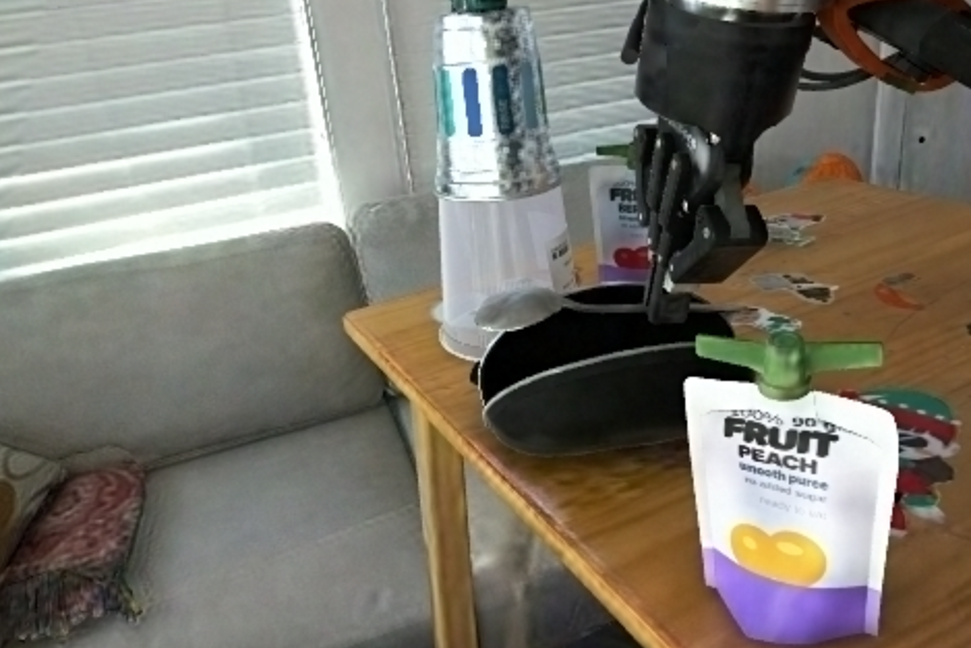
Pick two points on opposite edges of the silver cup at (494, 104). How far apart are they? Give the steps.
Actual span ≈ 7.6 cm
Edges: (437, 110), (546, 99)
Span in pixels = √((546 − 437)² + (110 − 99)²) = 110 px
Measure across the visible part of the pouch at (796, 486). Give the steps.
Actual span ≈ 7.8 cm
Edges: (695, 492), (896, 482)
Span in pixels = √((896 − 695)² + (492 − 482)²) = 201 px
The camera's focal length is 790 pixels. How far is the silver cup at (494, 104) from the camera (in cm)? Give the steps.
Distance = focal length × actual span ÷ span in pixels = 790 × 7.6 ÷ 110 = 54.6 cm
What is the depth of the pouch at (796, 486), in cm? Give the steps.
Distance = focal length × actual span ÷ span in pixels = 790 × 7.8 ÷ 201 = 30.7 cm
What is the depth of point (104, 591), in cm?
115.4
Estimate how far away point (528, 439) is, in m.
0.440
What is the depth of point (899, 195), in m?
0.845
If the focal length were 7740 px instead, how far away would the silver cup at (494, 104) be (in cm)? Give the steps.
Distance = focal length × actual span ÷ span in pixels = 7740 × 7.6 ÷ 110 = 534.8 cm
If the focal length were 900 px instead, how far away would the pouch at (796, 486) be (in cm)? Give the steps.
Distance = focal length × actual span ÷ span in pixels = 900 × 7.8 ÷ 201 = 34.9 cm
